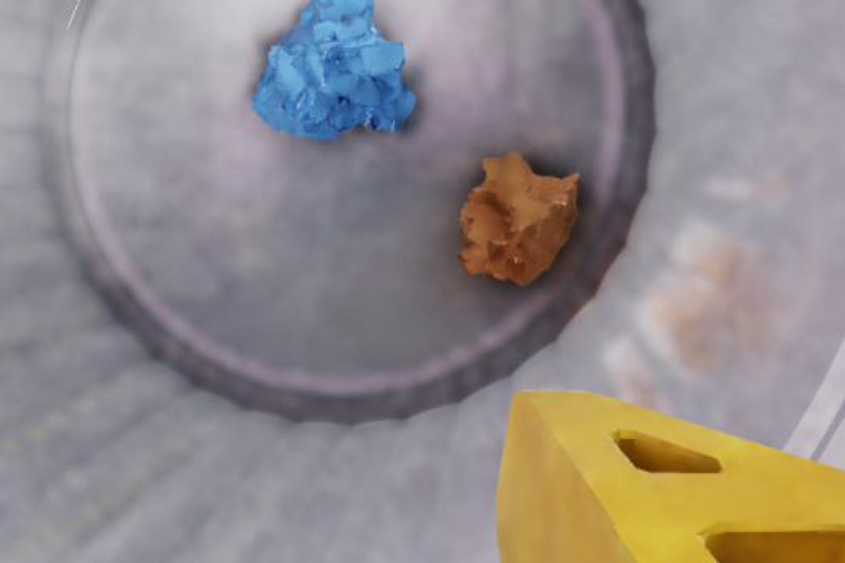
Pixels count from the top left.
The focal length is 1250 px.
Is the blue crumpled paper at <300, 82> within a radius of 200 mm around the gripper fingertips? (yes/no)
No.

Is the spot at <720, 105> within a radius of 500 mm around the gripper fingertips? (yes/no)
Yes.

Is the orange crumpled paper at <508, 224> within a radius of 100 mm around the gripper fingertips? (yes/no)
No.

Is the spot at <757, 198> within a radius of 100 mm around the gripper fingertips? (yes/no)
No.

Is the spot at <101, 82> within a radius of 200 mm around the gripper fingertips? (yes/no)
No.

